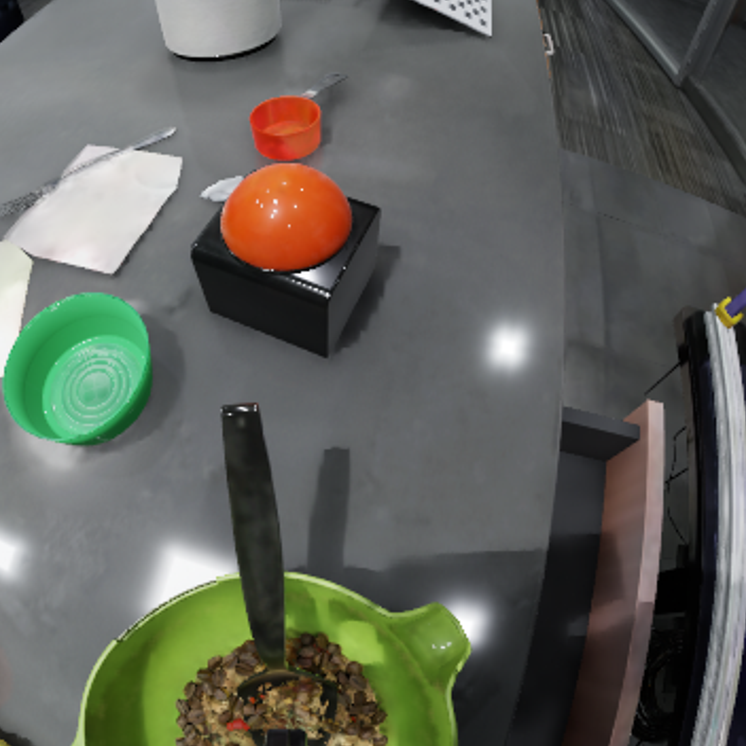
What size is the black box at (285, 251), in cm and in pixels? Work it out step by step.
True span ~ 12.3 cm
Edge pixels: (214, 216), (362, 290)
Span in pixels = sqrt((362 - 214)**2 + (290 - 216)**2) = 165 px
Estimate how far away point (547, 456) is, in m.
0.349
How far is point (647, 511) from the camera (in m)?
0.369
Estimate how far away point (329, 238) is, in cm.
31.5
